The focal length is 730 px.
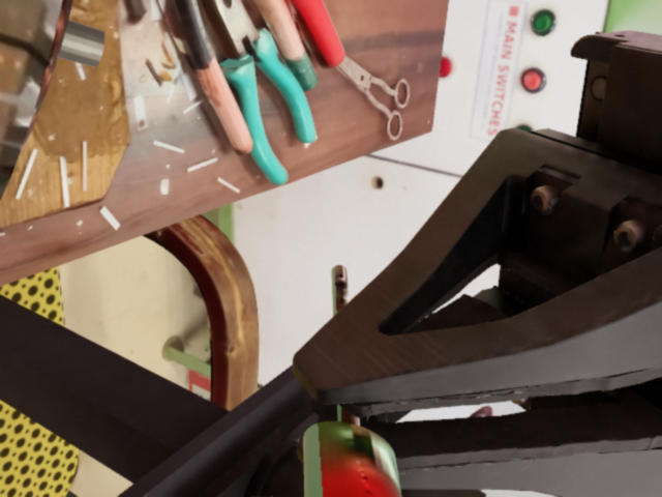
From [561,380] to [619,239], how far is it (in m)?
0.031

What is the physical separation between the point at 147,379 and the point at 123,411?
4.1 centimetres

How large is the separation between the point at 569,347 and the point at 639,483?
0.037 metres

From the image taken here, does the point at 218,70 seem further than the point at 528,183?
Yes

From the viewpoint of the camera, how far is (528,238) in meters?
0.152

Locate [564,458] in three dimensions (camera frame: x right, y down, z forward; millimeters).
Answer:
(40, 36, 124)

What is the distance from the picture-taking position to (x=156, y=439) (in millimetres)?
510

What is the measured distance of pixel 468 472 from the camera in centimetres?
12.2

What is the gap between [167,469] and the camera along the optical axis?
45.1 centimetres

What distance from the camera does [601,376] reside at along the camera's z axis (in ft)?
0.382

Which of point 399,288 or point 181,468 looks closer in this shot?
point 399,288

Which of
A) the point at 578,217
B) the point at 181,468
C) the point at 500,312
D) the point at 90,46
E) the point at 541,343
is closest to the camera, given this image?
the point at 541,343

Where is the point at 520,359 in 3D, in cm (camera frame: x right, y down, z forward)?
(3.0, 1.7, 11.3)

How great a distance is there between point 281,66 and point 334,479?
360 millimetres

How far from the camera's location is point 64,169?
0.335 metres

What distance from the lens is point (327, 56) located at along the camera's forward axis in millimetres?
459

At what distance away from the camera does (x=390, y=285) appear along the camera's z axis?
0.133 metres
